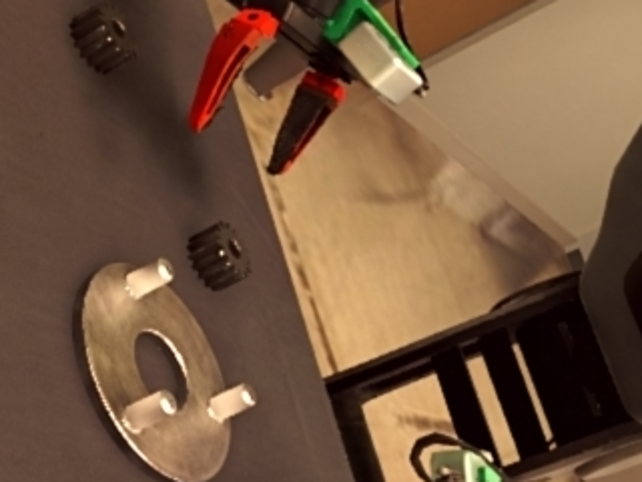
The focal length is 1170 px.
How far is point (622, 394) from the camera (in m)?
1.039
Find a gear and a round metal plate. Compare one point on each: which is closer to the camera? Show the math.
Gear: pixel (215, 252), depth ~ 78.5 cm
Round metal plate: pixel (203, 406), depth ~ 70.4 cm
Depths: 70.4 < 78.5
Closer: round metal plate
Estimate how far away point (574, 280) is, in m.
1.144
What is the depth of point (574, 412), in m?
1.118
